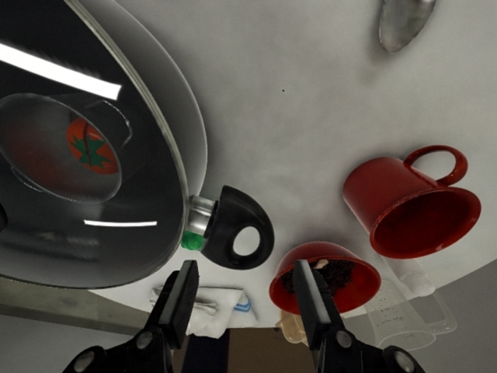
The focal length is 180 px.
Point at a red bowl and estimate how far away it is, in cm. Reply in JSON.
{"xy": [354, 291], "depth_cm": 30.1}
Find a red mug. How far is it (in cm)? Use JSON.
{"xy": [392, 206], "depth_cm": 15.7}
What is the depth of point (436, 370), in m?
0.454
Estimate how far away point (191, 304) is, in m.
0.099
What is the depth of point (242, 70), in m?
0.175
